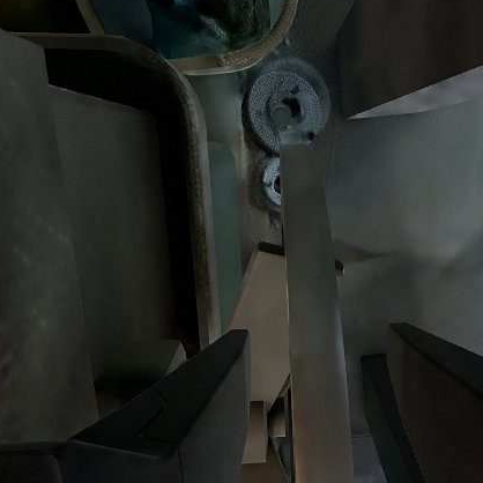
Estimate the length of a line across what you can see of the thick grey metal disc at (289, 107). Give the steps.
Real size ≈ 13.0 cm
Opposite edges: (242, 124), (318, 98)
Size in the image = √((318 − 242)² + (124 − 98)²) = 80 px
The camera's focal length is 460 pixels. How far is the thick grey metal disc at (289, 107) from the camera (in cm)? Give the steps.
Distance from the camera = focal length × real size / size in the image = 460 × 13.0 / 80 = 74.8 cm
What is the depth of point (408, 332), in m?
0.10
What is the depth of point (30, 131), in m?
0.14
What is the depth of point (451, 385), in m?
0.07
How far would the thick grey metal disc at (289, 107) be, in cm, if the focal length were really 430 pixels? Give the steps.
Distance from the camera = focal length × real size / size in the image = 430 × 13.0 / 80 = 69.9 cm
